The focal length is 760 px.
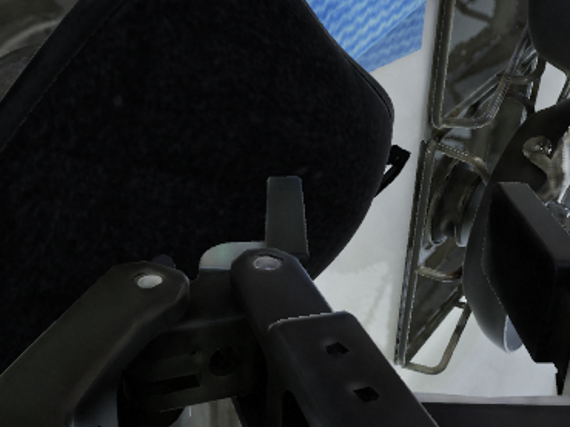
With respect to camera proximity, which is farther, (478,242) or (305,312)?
(478,242)

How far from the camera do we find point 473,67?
58.8cm

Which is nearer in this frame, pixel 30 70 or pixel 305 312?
pixel 305 312

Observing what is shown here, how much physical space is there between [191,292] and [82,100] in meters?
0.086

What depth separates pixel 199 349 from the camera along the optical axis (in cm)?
11.8

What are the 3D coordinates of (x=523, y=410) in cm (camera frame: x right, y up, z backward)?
(3.0, -2.5, -9.8)

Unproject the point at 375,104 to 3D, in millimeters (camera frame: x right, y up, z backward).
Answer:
(30, 36, -251)

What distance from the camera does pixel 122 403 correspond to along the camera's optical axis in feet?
0.408

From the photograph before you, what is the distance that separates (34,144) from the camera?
7.21 inches

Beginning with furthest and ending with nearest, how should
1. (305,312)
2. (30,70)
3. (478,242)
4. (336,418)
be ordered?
(478,242), (30,70), (305,312), (336,418)

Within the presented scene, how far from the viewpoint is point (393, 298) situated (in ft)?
1.920

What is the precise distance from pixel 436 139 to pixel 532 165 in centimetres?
6.4

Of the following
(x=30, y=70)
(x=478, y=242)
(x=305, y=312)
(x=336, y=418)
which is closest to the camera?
(x=336, y=418)

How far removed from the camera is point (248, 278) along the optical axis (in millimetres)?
118

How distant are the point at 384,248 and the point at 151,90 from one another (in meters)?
0.355

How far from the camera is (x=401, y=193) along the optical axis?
52.4cm

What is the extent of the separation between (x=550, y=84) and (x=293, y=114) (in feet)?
1.856

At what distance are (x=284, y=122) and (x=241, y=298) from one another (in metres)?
0.108

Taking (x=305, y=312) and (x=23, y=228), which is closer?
(x=305, y=312)

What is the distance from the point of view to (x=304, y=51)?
0.219m

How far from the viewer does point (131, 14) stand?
193 millimetres

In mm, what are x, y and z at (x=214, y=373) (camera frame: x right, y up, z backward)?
(-11, -26, -123)

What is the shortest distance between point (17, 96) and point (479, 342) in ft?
2.185
